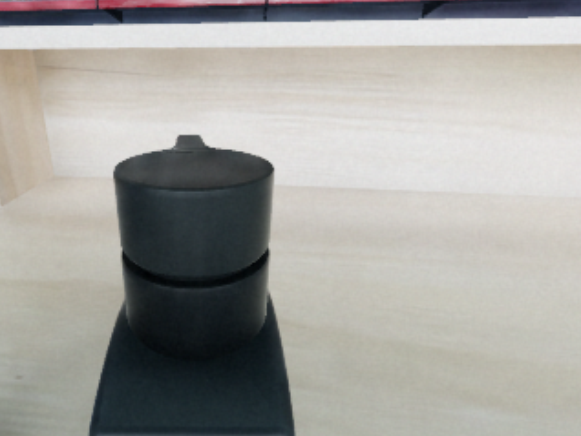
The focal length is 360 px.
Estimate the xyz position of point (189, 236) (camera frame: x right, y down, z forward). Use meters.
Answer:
(-0.018, 0.003, 0.057)

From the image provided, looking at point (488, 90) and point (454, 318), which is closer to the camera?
point (454, 318)

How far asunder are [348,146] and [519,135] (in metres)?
0.18

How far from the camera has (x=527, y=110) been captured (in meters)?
0.46

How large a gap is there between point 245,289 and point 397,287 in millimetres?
237

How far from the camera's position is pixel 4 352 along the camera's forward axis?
0.565 ft

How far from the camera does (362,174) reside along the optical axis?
475 millimetres

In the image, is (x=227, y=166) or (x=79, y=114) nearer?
(x=227, y=166)

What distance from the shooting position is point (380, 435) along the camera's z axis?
180mm

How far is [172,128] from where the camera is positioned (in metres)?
0.42

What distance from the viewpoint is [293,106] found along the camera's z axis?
42.8 cm

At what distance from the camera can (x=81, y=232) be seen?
30.0 cm

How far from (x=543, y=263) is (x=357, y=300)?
0.568 ft

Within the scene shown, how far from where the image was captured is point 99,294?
0.23m

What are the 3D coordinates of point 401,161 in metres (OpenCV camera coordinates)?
(0.117, -0.072, 0.473)

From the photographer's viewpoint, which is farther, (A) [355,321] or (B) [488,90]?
(B) [488,90]

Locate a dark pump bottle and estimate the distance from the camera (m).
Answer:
(178, 367), 0.066 m

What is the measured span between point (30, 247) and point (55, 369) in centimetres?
15.1
